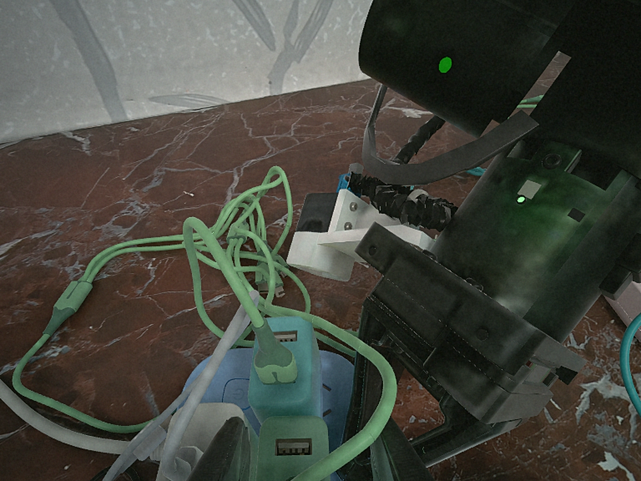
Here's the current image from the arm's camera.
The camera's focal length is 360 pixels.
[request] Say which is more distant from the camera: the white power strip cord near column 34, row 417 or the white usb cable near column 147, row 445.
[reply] The white power strip cord
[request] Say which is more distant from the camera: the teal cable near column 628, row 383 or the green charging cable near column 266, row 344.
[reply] The teal cable
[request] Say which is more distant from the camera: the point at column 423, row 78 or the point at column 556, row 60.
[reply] The point at column 556, row 60
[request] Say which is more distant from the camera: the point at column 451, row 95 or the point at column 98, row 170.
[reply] The point at column 98, row 170
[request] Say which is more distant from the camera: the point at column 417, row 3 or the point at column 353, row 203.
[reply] The point at column 353, row 203
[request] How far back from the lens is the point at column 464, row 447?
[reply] 4.7 in
